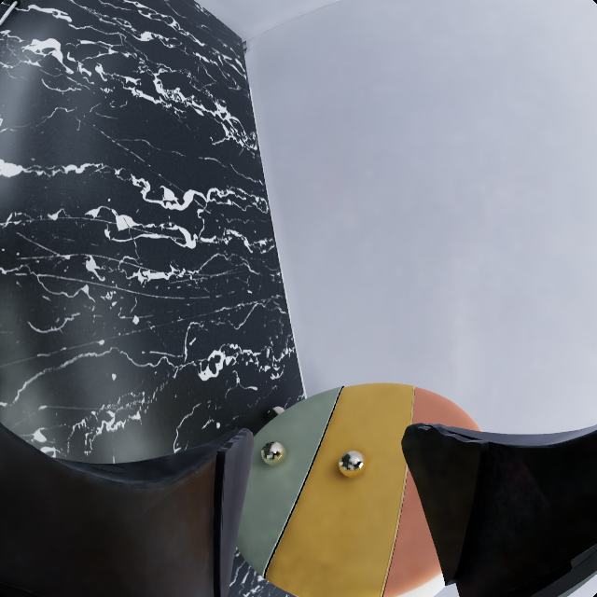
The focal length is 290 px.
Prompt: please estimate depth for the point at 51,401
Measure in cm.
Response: 12.9 centimeters

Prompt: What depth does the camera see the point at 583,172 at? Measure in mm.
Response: 239 millimeters

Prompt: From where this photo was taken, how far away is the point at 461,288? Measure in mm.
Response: 362 millimeters

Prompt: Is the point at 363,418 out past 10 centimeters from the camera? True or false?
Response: true

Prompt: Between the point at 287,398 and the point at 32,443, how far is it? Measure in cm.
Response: 33.0 centimeters

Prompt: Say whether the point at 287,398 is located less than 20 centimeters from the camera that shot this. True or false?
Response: false

